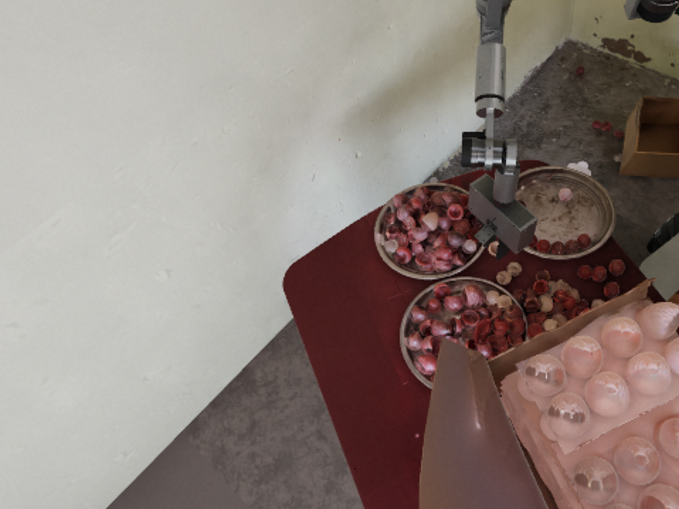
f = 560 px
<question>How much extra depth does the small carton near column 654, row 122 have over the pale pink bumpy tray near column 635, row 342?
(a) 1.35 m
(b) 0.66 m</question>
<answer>a</answer>
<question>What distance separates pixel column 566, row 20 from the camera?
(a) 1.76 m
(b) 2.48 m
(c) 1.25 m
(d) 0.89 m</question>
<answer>b</answer>
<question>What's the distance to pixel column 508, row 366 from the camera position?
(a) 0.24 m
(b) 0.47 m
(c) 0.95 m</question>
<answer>c</answer>
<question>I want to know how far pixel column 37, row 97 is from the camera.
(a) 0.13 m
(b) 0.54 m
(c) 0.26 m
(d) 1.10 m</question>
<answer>d</answer>
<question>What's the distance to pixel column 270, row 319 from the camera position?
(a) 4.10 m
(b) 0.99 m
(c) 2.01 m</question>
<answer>c</answer>
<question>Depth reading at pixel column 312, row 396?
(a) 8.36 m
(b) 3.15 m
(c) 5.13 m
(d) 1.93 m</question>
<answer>d</answer>
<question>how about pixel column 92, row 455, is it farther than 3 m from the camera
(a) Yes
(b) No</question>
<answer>b</answer>
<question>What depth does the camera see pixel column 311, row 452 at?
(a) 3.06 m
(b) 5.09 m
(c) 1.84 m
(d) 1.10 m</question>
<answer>c</answer>
